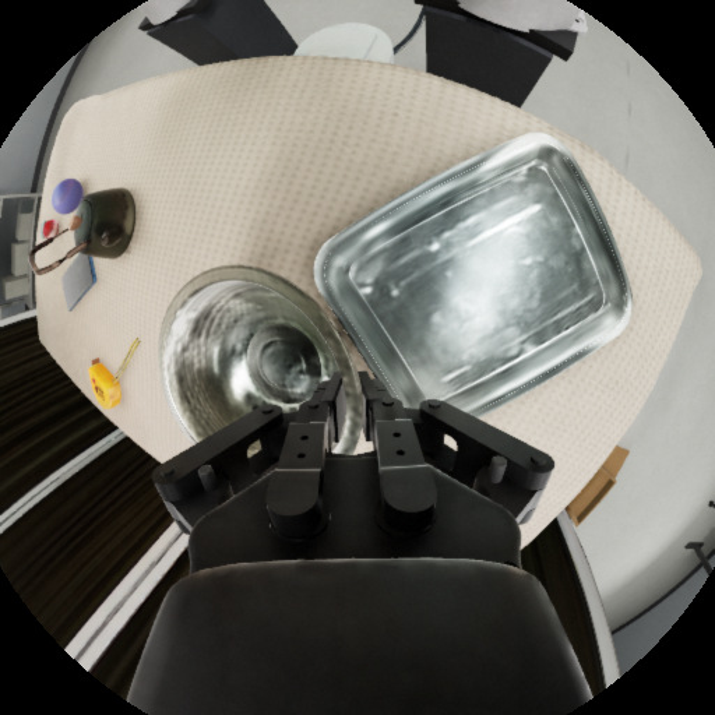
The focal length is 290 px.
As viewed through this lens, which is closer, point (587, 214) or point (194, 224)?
point (587, 214)

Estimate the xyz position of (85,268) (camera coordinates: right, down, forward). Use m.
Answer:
(-0.448, -0.146, 0.302)

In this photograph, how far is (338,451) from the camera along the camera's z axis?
5.46 inches

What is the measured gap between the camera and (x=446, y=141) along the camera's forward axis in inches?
7.25

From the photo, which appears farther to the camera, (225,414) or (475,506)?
(225,414)

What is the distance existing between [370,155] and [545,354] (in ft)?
0.758

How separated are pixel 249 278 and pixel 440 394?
19.6cm

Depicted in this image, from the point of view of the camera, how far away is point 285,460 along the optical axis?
2.87 inches

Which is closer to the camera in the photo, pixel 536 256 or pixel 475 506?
pixel 475 506

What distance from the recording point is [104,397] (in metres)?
0.347

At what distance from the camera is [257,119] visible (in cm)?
20.3

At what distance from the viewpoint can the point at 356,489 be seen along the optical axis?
0.070m

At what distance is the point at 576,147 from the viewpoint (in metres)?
0.154

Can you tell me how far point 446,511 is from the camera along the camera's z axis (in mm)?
60

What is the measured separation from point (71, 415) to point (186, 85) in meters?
1.093

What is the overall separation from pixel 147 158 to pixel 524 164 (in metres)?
0.429

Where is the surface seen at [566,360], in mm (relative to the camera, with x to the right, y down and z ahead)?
(182, 3, 202)
